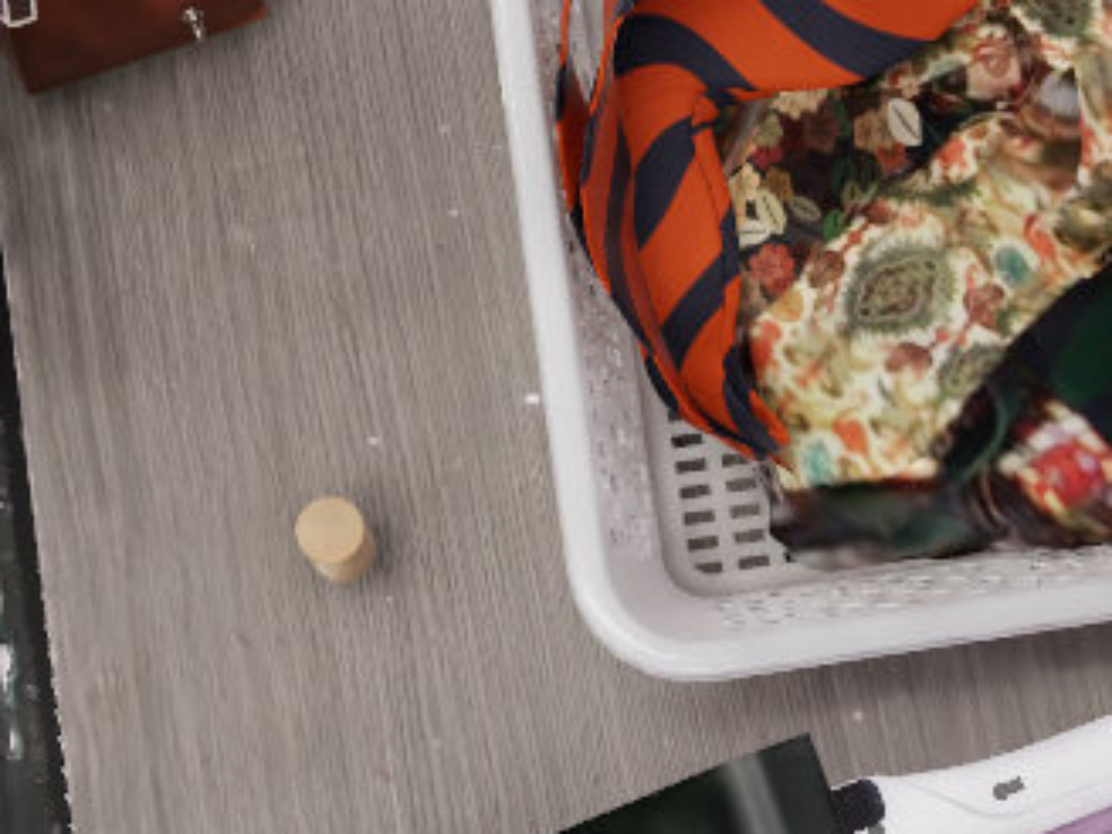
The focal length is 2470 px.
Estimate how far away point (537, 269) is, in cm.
85.8
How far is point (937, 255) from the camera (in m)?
0.915
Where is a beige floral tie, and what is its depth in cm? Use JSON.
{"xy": [1032, 161], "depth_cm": 92.7}
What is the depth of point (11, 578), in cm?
91.7
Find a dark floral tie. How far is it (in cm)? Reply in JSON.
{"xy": [839, 147], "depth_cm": 92.3}
